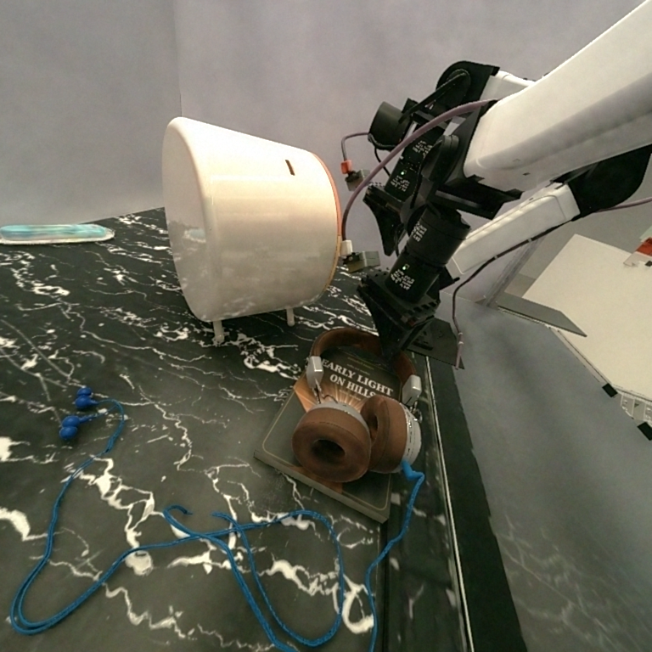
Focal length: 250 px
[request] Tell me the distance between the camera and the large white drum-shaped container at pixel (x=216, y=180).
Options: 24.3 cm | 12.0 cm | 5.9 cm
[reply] 24.3 cm
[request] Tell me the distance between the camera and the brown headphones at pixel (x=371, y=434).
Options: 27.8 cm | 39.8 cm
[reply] 27.8 cm
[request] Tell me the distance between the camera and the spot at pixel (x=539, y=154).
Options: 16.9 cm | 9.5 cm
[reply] 16.9 cm
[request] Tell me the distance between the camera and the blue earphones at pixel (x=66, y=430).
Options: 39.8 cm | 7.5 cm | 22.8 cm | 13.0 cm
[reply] 22.8 cm
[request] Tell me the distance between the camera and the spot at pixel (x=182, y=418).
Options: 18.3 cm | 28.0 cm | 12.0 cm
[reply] 28.0 cm
